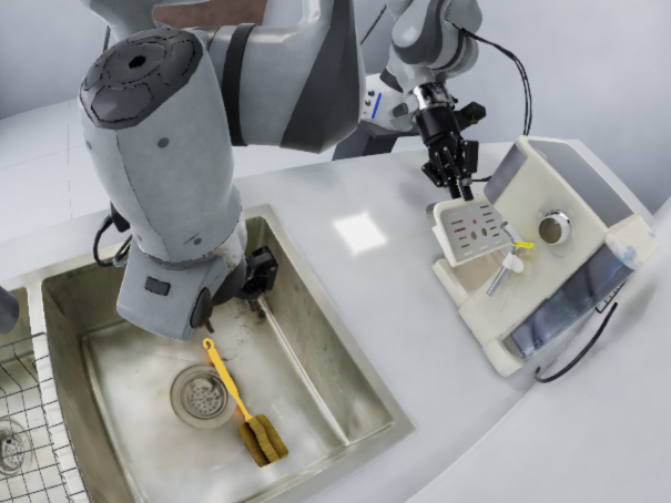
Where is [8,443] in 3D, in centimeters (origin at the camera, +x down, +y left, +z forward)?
(31.6, 55.8, 38.1)

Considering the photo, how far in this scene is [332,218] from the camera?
63.7 centimetres

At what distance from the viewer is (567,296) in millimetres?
400

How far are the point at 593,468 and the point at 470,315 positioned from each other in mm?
403

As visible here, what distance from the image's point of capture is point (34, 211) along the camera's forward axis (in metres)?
1.382

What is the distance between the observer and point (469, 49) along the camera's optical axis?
1.801 feet

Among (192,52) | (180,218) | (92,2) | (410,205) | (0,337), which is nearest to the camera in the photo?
(192,52)

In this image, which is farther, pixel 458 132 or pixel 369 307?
pixel 458 132

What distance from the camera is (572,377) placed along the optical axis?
38.4cm

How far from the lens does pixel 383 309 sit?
0.541m

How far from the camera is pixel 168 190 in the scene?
7.04 inches

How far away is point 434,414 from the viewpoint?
44.9cm

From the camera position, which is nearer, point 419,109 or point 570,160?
point 570,160

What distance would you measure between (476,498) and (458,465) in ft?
0.527

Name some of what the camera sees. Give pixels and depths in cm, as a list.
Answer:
- silver perforated steel grate (469,216): 61.5 cm
- drip tray (430,215): 58.6 cm
- yellow sponge brush (258,425): 49.3 cm
- dispenser machine (559,314): 41.6 cm
- sink drain strainer (197,401): 55.3 cm

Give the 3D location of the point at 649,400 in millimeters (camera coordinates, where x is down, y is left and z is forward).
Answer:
(98, -208, 165)

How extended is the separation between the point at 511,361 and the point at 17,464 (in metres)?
0.825

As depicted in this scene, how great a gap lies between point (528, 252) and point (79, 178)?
200.9 centimetres
